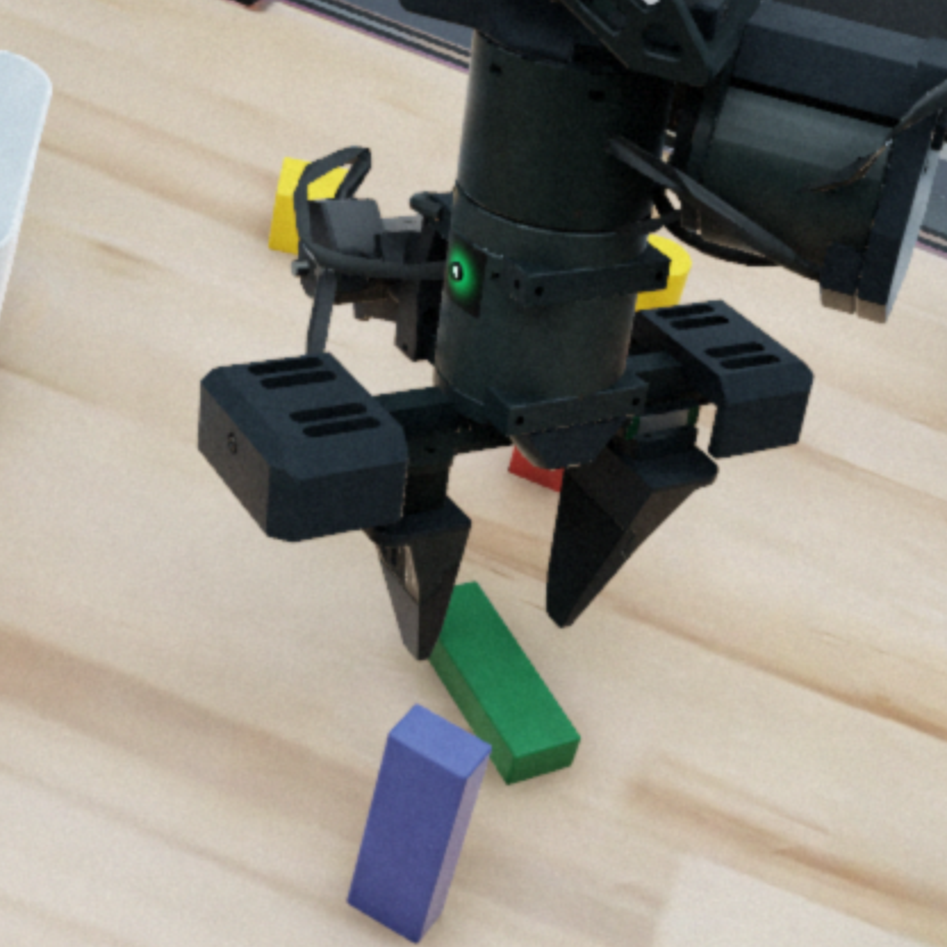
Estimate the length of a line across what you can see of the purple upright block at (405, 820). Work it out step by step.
Physical size ≈ 2.8 cm
Opposite edges: (369, 809), (464, 838)
Size in the image = √((464 - 369)² + (838 - 809)²) = 99 px
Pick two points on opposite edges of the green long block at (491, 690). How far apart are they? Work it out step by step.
Physical size ≈ 2.9 cm
Opposite edges: (460, 711), (532, 663)
Size in the image = √((532 - 460)² + (711 - 663)²) = 87 px
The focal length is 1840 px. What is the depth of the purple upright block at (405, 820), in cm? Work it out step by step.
Distance = focal length · physical size / size in the image = 1840 · 2.8 / 99 = 52.0 cm
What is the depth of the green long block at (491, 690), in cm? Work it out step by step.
Distance = focal length · physical size / size in the image = 1840 · 2.9 / 87 = 61.3 cm
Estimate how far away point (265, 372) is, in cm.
52.5
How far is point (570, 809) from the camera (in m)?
0.59
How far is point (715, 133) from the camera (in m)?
0.48
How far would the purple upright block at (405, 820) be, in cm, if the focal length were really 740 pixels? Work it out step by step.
Distance = focal length · physical size / size in the image = 740 · 2.8 / 99 = 20.9 cm
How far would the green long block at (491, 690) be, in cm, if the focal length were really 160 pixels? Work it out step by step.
Distance = focal length · physical size / size in the image = 160 · 2.9 / 87 = 5.3 cm
